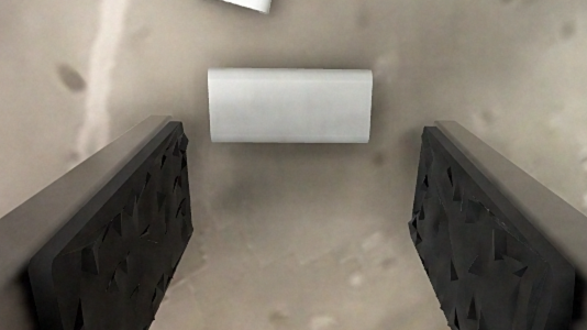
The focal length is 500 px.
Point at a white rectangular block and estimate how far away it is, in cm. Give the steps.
Pixel: (285, 99)
Edges: (208, 104), (371, 106)
Size in the image = sqrt((371 - 208)**2 + (106 - 104)**2) = 163 px
Physical size ~ 3.2 cm
Distance = focal length * physical size / size in the image = 500 * 3.2 / 163 = 9.8 cm
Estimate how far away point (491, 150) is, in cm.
7.2
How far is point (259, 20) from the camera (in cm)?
9.6
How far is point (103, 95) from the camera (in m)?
0.10
